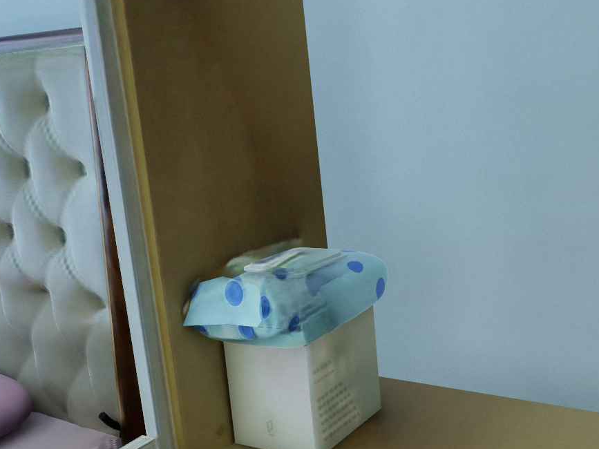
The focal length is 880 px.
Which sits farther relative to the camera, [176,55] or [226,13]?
[226,13]

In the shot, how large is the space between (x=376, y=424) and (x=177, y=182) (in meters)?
0.38

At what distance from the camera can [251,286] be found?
92.2cm

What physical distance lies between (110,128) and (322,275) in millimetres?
278

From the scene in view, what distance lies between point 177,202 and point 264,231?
16.3cm

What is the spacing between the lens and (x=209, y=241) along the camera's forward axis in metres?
0.99

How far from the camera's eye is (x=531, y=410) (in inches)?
41.87

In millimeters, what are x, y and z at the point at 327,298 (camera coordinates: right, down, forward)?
(30, 79, 953)

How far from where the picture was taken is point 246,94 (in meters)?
1.04

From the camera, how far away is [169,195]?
93.3 cm

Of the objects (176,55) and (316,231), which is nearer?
(176,55)

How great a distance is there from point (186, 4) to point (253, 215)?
26.0cm

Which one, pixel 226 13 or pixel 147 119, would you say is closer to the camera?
pixel 147 119

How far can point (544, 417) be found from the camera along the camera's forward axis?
1.04 m

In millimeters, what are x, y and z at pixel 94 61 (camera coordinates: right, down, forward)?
(-204, -161, 872)

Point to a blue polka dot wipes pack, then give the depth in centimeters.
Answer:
[311,281], 95.3 centimeters

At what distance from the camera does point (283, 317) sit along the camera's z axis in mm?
910

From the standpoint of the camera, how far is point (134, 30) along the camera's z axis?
2.889 ft
